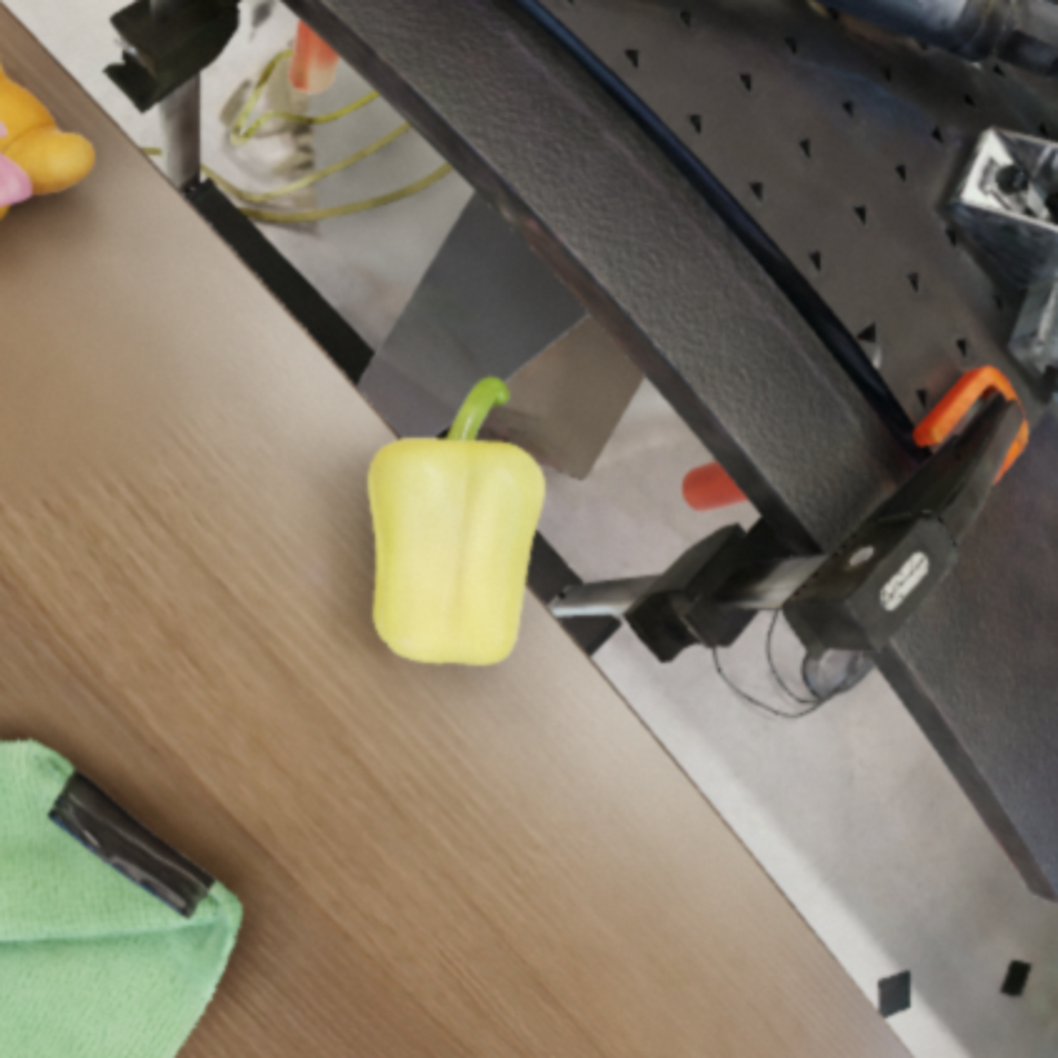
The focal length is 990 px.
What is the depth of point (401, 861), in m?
0.280
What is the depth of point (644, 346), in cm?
25.7
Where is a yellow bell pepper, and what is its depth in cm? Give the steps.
Position in the image: (438, 518)
Endpoints: (456, 415), (456, 662)
Size in pixels = 662 - 415 = 247 px
Physical size ≈ 6.4 cm
Depth = focal length · physical size / size in pixels = 990 · 6.4 / 247 = 25.7 cm
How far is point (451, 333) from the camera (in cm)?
58.5
